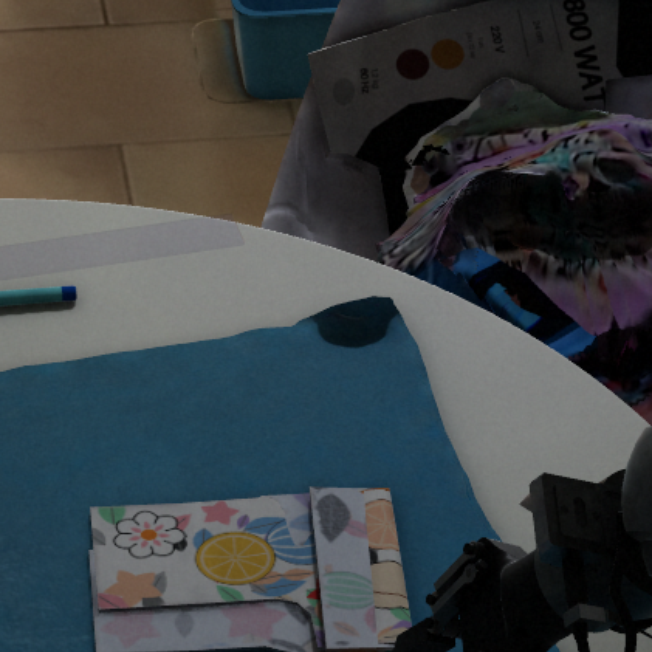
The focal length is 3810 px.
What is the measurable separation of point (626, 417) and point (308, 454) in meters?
0.219

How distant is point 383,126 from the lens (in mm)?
3137

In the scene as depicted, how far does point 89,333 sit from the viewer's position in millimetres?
2573

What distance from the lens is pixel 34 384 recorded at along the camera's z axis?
8.252ft

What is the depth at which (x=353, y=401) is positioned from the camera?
2514 mm

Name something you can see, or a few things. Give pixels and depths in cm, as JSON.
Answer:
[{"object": "clear plastic ruler", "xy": [197, 234], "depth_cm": 265.8}, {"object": "multicoloured fabric remnant", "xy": [595, 234], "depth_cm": 299.1}]

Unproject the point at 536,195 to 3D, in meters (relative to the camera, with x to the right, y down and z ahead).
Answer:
(0.166, -0.102, 2.999)

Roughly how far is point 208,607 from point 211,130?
1.742 metres

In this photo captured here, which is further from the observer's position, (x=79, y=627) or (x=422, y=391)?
(x=422, y=391)

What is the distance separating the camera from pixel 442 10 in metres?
3.137

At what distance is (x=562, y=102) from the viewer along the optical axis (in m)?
3.149

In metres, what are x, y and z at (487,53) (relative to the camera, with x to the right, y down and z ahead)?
(0.132, -0.224, 3.135)

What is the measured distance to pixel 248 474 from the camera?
2.456m

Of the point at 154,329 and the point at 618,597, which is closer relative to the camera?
the point at 618,597

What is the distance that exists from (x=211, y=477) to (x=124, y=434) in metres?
0.070

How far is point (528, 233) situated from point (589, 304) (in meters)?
0.074

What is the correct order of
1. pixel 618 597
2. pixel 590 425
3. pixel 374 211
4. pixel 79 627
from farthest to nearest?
pixel 374 211, pixel 590 425, pixel 79 627, pixel 618 597

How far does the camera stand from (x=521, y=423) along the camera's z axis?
2518 millimetres
